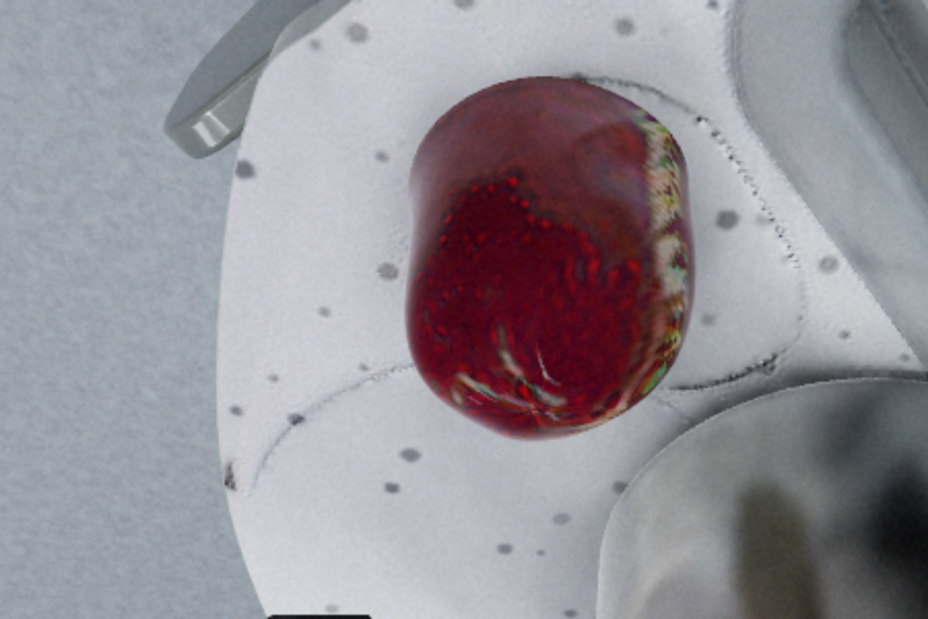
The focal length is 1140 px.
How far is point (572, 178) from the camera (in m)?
0.141
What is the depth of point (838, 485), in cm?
16.6
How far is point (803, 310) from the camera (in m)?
0.181
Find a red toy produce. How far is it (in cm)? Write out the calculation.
Position in the image: (533, 246)
Endpoints: (408, 258), (694, 258)
Apparent span = 694 − 408 = 286 px
True span ≈ 3.7 cm
Depth = focal length × true span ÷ apparent span = 1140 × 3.7 ÷ 286 = 14.7 cm
